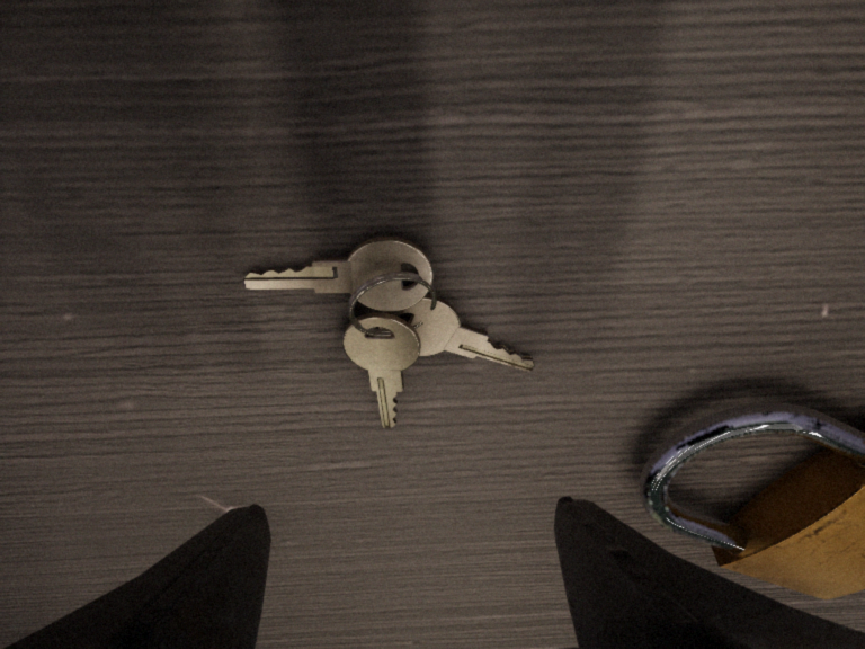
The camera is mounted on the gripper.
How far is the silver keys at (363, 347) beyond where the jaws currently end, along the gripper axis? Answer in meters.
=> 0.039 m
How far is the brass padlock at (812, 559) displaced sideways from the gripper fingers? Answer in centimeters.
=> right by 11.8 cm
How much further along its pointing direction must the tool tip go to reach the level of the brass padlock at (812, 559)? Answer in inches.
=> 1.0 in
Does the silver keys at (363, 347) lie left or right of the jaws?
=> left
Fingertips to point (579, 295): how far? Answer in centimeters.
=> 6.0 cm
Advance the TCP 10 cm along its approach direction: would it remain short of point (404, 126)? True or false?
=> false
